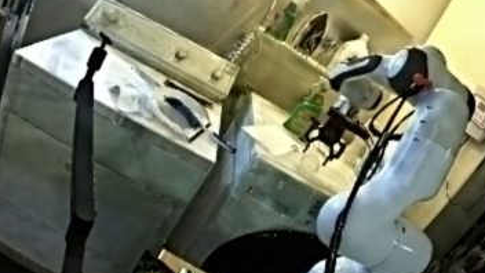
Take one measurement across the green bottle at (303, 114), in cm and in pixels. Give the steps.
True size ≈ 20.2 cm
Edge pixels: (288, 130), (322, 96)
Size in pixels = √((322 − 288)² + (130 − 96)²) = 48 px
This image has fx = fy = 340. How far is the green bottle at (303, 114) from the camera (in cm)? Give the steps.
Distance from the camera = focal length × true size / size in pixels = 340 × 20.2 / 48 = 143.1 cm
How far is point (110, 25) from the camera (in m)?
1.37
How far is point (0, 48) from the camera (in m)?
1.30
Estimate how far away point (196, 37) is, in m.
1.82
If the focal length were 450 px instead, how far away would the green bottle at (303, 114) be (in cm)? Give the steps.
Distance from the camera = focal length × true size / size in pixels = 450 × 20.2 / 48 = 189.4 cm
